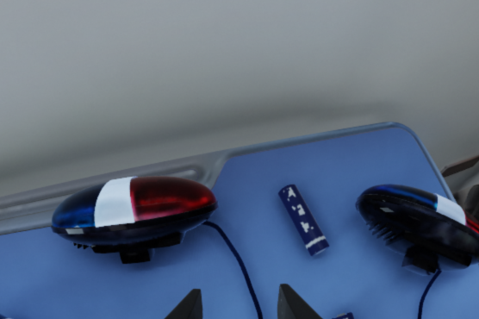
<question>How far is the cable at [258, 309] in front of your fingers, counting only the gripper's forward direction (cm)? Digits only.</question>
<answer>4</answer>
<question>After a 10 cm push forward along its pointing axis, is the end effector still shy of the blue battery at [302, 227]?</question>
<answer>no</answer>
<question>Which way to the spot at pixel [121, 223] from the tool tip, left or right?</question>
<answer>left</answer>
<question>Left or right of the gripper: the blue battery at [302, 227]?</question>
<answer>right</answer>
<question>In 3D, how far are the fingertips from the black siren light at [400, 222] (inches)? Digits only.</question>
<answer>4</answer>
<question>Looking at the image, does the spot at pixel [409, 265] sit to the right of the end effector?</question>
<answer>yes</answer>
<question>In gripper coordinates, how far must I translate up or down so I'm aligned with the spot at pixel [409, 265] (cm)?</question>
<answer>down by 3</answer>
